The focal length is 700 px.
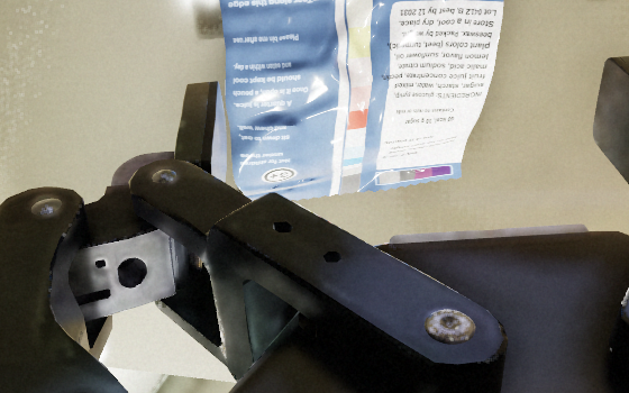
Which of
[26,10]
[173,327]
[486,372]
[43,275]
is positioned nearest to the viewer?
[486,372]

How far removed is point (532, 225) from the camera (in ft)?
0.798

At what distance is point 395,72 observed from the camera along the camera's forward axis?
17.0 cm

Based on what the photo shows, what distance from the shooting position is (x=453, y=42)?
0.165 m

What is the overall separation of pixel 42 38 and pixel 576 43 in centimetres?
13.4

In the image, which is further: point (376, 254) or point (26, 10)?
point (26, 10)

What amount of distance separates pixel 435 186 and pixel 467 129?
3.6 cm

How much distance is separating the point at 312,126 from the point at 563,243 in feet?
0.291

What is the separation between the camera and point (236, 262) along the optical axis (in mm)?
95

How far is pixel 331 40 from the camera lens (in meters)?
0.163

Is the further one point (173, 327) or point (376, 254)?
point (173, 327)

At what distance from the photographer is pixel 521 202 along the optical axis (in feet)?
0.763

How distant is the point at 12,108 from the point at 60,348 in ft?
0.372

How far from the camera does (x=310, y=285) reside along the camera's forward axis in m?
0.084

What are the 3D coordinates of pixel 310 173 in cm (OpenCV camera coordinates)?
(-0.1, -0.7, 19.6)

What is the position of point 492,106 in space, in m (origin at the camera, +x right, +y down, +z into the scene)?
(0.050, -0.025, 0.196)

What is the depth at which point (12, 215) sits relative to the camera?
106 millimetres
